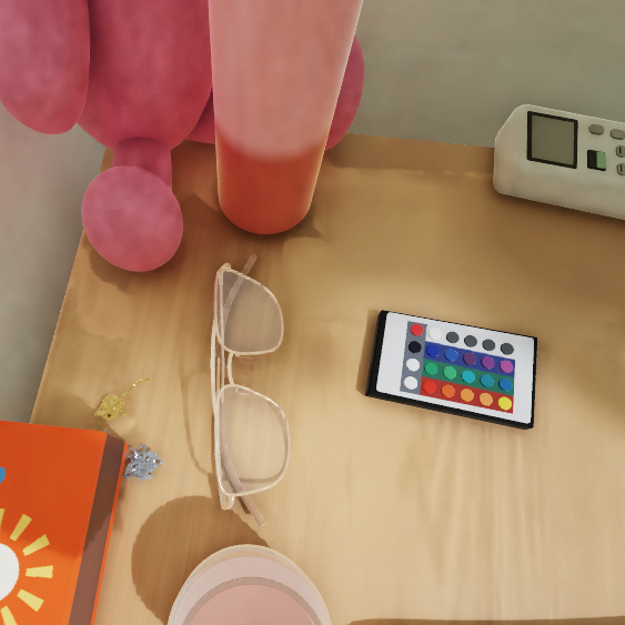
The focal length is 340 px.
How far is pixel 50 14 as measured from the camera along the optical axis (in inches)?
5.99

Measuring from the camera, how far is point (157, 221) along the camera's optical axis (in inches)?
7.19

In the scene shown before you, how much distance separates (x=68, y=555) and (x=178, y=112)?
0.776 feet

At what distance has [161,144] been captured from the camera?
22.8cm

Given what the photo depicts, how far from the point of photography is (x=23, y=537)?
97 millimetres

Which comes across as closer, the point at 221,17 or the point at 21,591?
the point at 21,591

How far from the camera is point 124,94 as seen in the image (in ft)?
0.65

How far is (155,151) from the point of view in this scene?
0.22m

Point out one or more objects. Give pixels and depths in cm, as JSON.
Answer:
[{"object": "orange box", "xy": [24, 494], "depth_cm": 10.5}, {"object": "white air conditioner remote", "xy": [538, 160], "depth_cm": 29.0}, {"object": "small white colour button remote", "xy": [407, 372], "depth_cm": 21.0}, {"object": "gold rimmed eyeglasses", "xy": [255, 452], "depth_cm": 16.3}]

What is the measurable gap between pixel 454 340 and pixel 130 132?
0.22m

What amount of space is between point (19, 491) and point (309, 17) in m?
0.21

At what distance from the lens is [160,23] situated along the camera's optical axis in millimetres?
194

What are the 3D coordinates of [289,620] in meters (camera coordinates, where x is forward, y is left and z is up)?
(0.109, 0.008, -0.124)

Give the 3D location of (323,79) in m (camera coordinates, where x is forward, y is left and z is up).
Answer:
(0.184, 0.002, 0.088)

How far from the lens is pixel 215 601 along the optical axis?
0.345 ft

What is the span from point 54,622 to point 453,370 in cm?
23.1
